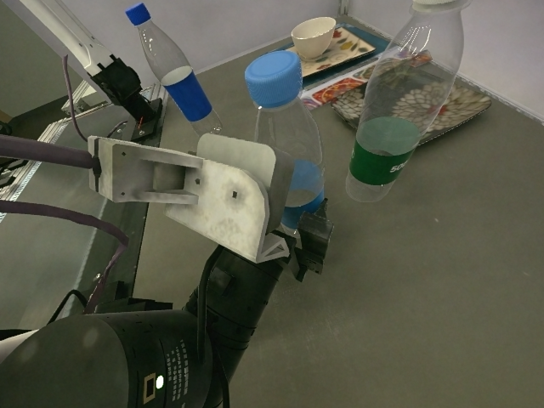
The distance between the lens and the clear bottle at column 154, row 42 is 27.9 centimetres.
The white dish at column 317, row 39 has a depth from the camera of 45.2 centimetres.
In the real scene, the spot at column 352, row 240 and the spot at column 15, row 266 are separated by 69.8 centimetres, point to point.
In the comparison between the spot at column 165, row 224 and the blue bottle cap at column 271, row 87, the closer to the camera is the blue bottle cap at column 271, row 87.
